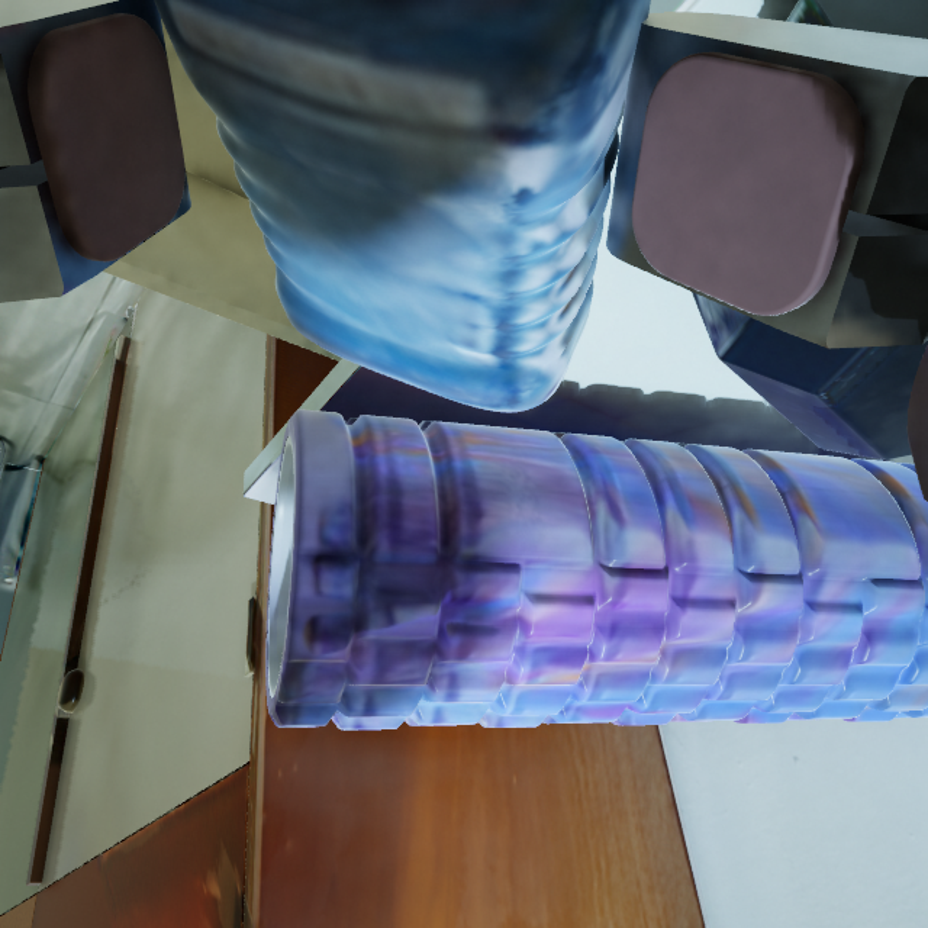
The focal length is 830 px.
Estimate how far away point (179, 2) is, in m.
0.115
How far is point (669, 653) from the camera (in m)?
0.341
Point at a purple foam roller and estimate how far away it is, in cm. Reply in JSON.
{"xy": [554, 599], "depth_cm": 32.0}
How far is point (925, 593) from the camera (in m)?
0.374
